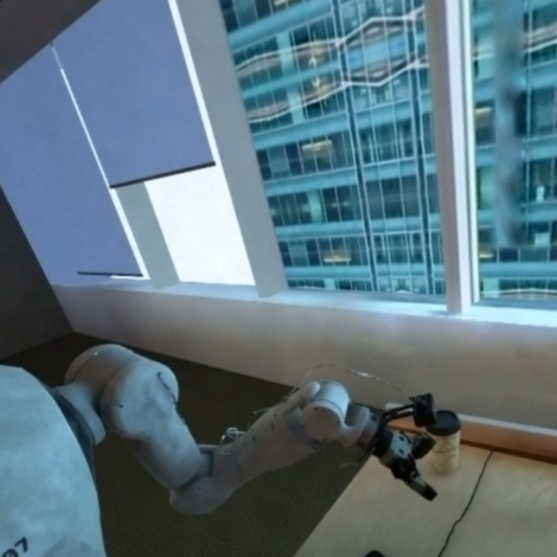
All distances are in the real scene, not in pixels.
- Give an estimate of the distance between the point at 4,503 and the point at 287,421. Answer in a sentence.
- Measured point to point, the point at 4,503 and the point at 287,421 are 0.390 metres apart.
- Let me know the depth of the point at 24,386. Answer in a sentence.
- The point at 24,386 sits 0.540 metres from the camera.
- Could you tell me how far apart the point at 58,524 and the point at 151,367 really are? Answer in a sentence.
- In the real scene, the point at 58,524 and the point at 151,367 are separated by 0.222 metres, point to point.
- Guess how far the point at 58,524 is from the lens. Answer in a sentence.
- Measured from the camera, the point at 58,524 is 0.461 metres away.
- If I'm looking through this camera, how far away is the point at 422,517? Answer in a sentence.
- The point at 422,517 has a depth from the camera of 0.780 metres.
- Tell me the distance from the viewpoint to the point at 6,527. Answer in a sentence.
- The camera is separated from the point at 6,527 by 0.427 metres.
